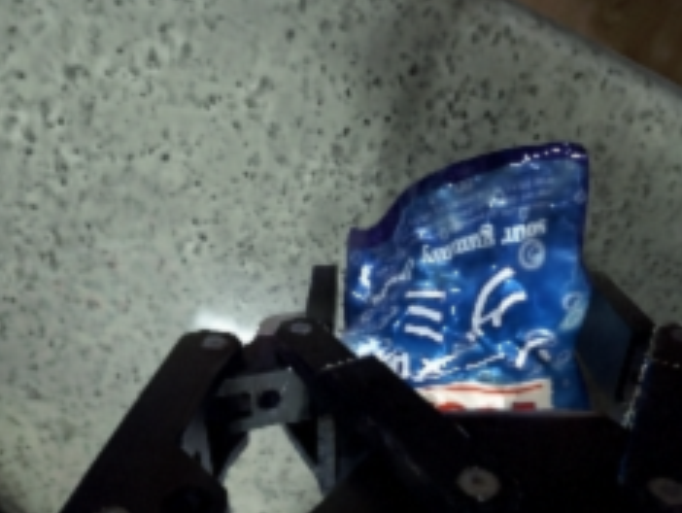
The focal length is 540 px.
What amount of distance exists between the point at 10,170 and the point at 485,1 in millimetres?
201

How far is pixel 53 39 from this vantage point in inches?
8.63

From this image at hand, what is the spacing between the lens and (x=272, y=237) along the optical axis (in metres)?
0.231

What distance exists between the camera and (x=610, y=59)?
0.209 meters

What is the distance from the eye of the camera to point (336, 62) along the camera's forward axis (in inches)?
8.40

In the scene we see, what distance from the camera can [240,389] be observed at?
4.43 inches

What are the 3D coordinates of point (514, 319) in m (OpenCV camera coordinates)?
(0.049, 0.019, 0.150)

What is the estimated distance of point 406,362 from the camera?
6.10 inches

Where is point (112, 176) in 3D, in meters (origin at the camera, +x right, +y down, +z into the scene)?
(-0.096, -0.031, 0.230)

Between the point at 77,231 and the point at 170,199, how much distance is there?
0.046 metres

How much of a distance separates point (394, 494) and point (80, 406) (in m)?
0.232

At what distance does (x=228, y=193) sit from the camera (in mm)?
228

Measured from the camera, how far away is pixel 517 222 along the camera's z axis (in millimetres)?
145

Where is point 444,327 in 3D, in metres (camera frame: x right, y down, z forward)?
(0.029, 0.021, 0.148)

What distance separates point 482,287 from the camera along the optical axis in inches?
5.76

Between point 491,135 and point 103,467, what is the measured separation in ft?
0.601
